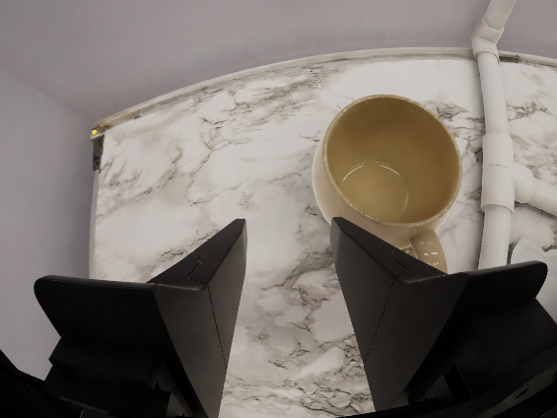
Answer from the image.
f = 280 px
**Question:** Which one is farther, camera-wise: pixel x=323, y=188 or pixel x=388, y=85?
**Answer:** Pixel x=388, y=85, it's more distant.

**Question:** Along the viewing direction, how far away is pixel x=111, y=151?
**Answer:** Depth: 12.0 in.

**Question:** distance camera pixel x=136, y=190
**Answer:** 11.1 in or so.

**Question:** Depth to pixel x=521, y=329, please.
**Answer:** Depth: 1.3 in.

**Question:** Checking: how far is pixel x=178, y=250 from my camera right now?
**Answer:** About 10.0 in from the camera.

